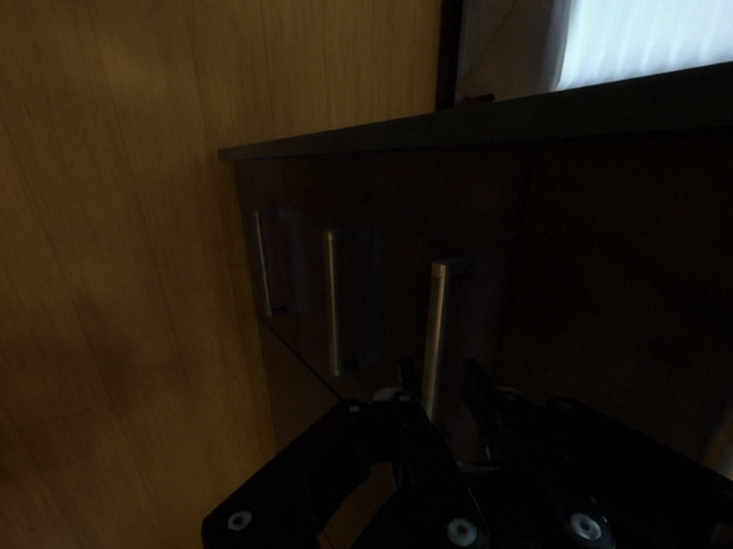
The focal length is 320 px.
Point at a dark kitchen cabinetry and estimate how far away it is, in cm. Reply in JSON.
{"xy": [253, 181], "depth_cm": 53.7}
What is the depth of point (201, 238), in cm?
69.2
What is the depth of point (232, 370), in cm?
83.0
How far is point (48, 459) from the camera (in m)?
0.643
